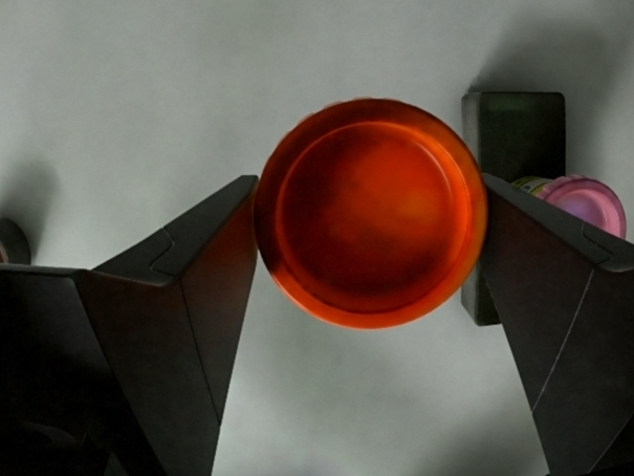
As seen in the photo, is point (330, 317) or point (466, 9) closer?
point (330, 317)

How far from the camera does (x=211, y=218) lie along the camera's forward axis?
0.272 ft

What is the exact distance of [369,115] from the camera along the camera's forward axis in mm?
90

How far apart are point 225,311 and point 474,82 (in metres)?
0.209

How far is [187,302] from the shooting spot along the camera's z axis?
0.067 metres

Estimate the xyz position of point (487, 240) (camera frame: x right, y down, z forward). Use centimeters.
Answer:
(3.7, 0.1, 9.9)

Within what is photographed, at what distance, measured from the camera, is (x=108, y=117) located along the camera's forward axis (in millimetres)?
247

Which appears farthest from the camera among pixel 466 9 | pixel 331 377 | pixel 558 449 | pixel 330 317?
pixel 331 377

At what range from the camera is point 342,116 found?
91 millimetres

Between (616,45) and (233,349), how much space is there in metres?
0.278

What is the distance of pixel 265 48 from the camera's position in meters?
0.236

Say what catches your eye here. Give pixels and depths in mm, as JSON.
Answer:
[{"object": "tape roll", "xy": [6, 241], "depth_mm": 246}]

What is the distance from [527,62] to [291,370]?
0.754ft

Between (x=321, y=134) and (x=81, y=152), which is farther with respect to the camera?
(x=81, y=152)

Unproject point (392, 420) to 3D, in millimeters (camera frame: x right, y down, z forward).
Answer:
(48, 121, 294)

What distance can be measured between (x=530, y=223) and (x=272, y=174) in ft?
0.167

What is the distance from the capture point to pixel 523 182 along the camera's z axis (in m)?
0.210

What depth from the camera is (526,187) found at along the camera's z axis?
20.2 cm
